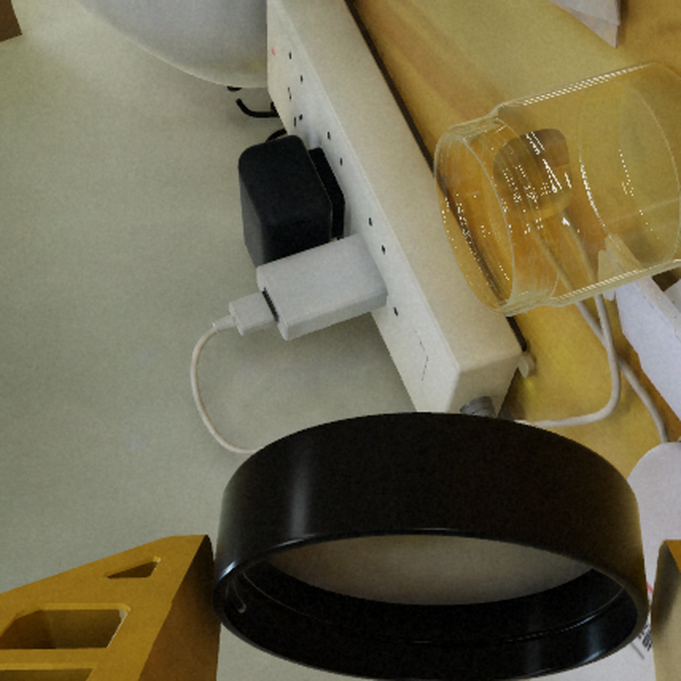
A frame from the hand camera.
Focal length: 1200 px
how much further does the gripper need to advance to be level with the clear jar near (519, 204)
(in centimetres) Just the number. 12.7
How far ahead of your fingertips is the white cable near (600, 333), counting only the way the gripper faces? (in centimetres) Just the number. 19.8
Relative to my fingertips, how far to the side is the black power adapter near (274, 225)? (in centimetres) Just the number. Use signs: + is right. -6.3
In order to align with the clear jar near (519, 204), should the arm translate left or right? right
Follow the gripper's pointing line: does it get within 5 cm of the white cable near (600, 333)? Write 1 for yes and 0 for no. 0
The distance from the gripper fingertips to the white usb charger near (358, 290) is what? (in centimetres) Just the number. 32.3
